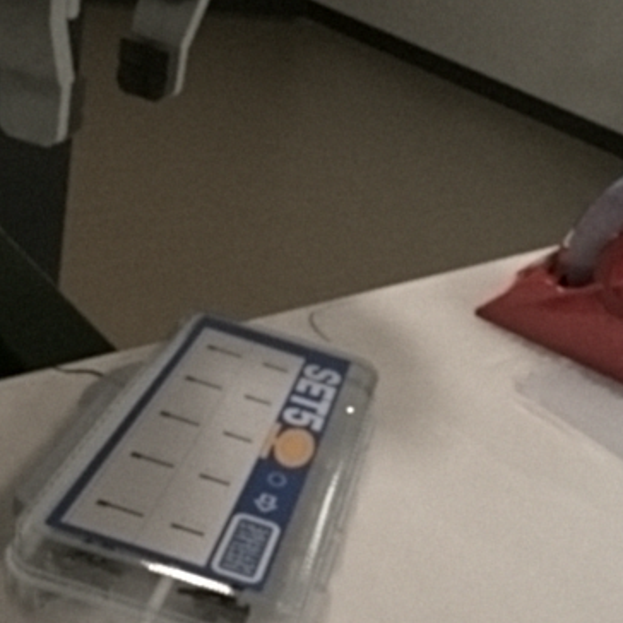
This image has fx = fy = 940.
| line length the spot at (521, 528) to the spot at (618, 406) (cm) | 11.1 |
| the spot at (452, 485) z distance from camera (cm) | 29.6 |
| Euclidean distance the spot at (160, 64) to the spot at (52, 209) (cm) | 59.0 |
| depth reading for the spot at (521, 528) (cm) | 28.3 |
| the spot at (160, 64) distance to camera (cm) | 32.8 |
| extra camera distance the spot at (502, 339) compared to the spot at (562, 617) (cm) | 15.5 |
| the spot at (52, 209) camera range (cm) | 88.9 |
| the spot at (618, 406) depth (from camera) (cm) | 37.2 |
